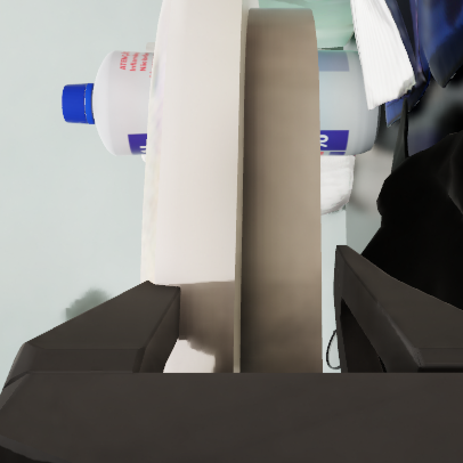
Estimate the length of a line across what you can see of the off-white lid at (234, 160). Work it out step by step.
Actual size ~ 3.7 cm
Endpoints: (145, 160), (320, 160)
Apparent size = 320 - 145 = 175 px
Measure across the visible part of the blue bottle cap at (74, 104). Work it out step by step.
Actual size ~ 3.0 cm
Endpoints: (74, 84), (75, 122)
Apparent size = sqrt((75 - 74)**2 + (122 - 84)**2) = 38 px
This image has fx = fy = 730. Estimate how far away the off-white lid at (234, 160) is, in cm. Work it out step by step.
Depth = focal length * actual size / apparent size = 730 * 3.7 / 175 = 15.4 cm
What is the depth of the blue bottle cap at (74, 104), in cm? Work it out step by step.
Depth = focal length * actual size / apparent size = 730 * 3.0 / 38 = 57.6 cm
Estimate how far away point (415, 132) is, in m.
0.45
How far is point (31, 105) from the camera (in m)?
0.76
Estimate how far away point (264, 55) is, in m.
0.16
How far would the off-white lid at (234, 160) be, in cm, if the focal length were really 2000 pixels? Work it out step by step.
Depth = focal length * actual size / apparent size = 2000 * 3.7 / 175 = 42.3 cm
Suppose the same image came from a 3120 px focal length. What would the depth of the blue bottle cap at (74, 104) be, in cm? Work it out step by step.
Depth = focal length * actual size / apparent size = 3120 * 3.0 / 38 = 246.3 cm
